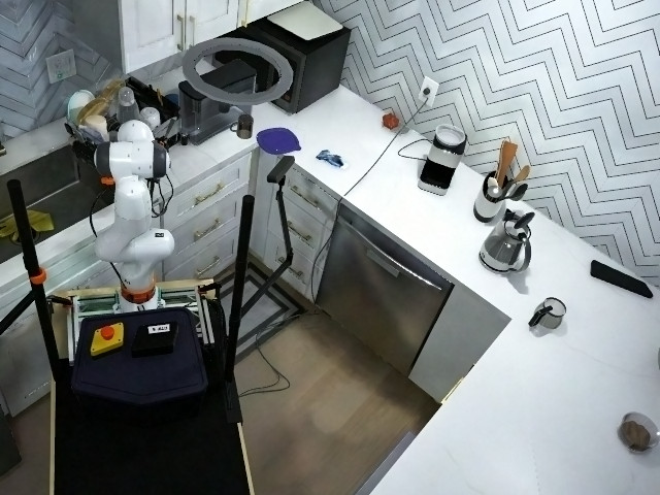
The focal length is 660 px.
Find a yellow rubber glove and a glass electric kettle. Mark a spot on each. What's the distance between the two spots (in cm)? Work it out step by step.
Yellow rubber glove: pixel (34, 217), depth ≈ 274.8 cm
Glass electric kettle: pixel (509, 229), depth ≈ 269.4 cm
Gap across the image ≈ 197.4 cm
Depth gap = 274.8 - 269.4 = 5.4 cm
Straight-line distance = √(gap across the image² + depth gap²) = √(197.4² + 5.4²) = 197.5 cm
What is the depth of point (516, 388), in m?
2.331
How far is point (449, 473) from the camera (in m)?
2.072
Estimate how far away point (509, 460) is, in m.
2.139
